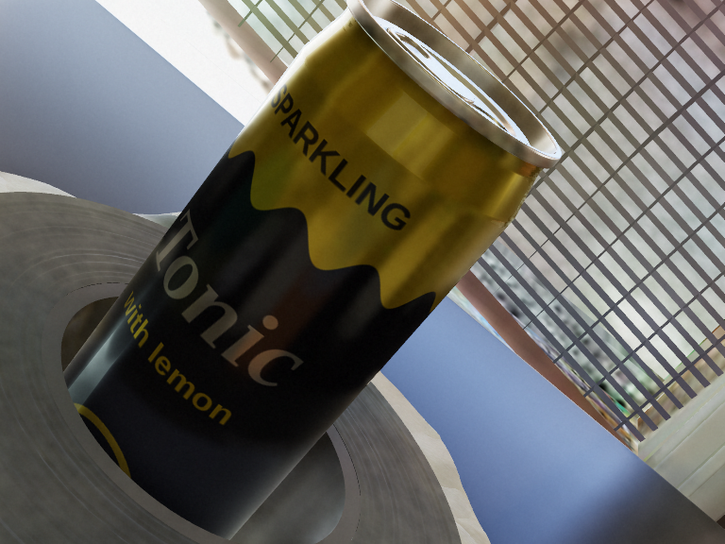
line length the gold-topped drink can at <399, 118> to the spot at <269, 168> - 29mm
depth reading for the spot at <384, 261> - 208mm
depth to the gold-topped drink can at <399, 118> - 198mm
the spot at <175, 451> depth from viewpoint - 226mm
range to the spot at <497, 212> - 211mm
